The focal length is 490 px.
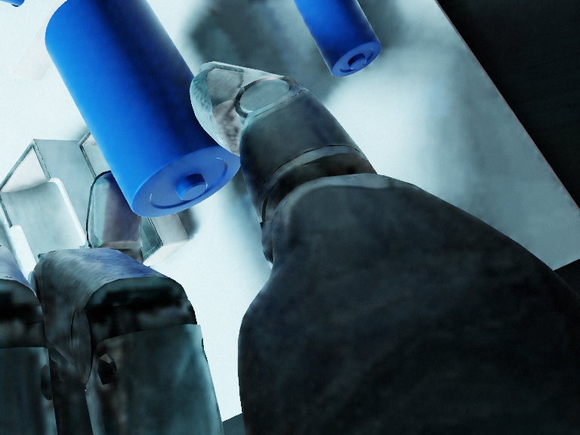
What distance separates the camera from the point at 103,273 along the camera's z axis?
0.071 metres

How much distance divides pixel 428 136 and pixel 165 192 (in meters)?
0.071

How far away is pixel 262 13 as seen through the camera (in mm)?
152

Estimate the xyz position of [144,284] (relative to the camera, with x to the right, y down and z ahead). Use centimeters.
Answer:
(-2.0, 0.9, 6.9)

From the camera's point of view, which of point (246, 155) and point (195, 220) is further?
point (195, 220)

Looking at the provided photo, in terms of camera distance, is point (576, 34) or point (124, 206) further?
point (124, 206)

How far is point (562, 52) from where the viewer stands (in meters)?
0.115

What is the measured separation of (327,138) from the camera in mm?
87

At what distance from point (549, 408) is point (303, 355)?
2.2 centimetres

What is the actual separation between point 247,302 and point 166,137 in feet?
0.225

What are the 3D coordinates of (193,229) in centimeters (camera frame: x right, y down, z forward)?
(-3.5, 0.5, 17.7)

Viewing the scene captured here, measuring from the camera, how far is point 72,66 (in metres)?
0.132

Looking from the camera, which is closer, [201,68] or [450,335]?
[450,335]

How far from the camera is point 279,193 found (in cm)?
8.2

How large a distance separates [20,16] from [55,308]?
174 millimetres

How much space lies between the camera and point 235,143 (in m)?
0.115

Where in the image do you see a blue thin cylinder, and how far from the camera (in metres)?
(343, 41), 0.122 metres

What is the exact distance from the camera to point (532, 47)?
0.389 ft
